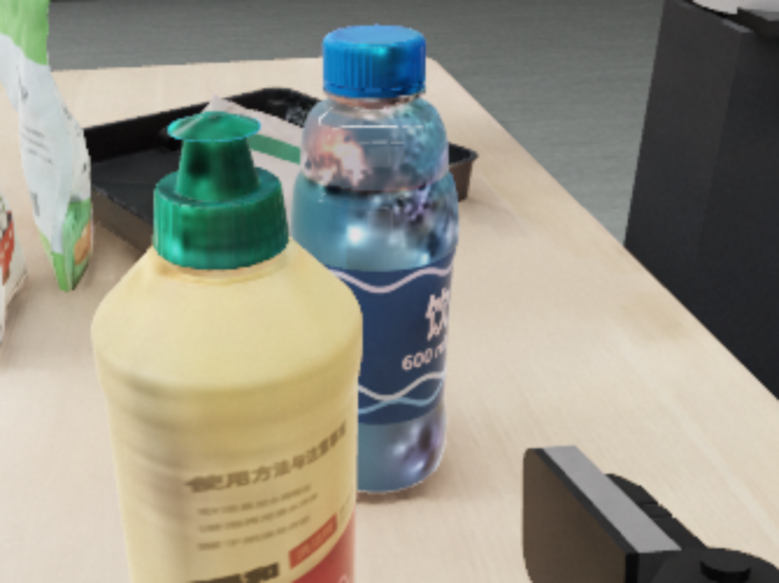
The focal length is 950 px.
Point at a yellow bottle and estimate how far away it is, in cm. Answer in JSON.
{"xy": [243, 402], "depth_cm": 18.9}
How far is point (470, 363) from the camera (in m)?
0.548
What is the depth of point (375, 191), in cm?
37.2
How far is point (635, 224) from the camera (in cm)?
91.0
